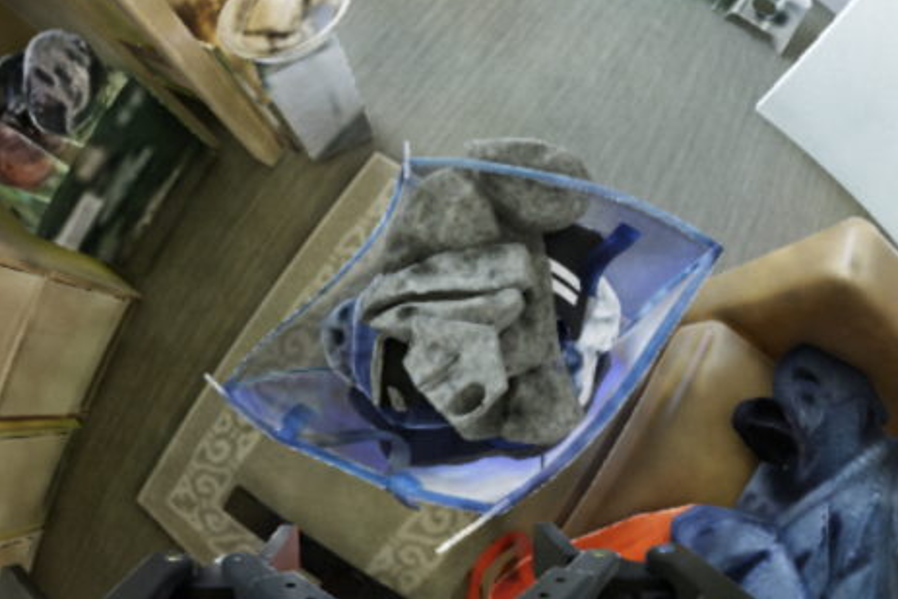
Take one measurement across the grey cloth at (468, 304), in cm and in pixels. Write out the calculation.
Actual size: about 19.5 cm
Opposite edges: (361, 302), (554, 306)
Apparent size = sqrt((554 - 361)^2 + (306 - 302)^2) = 193 px
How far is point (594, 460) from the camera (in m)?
0.660
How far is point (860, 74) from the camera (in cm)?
60.8
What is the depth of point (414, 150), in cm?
107.2
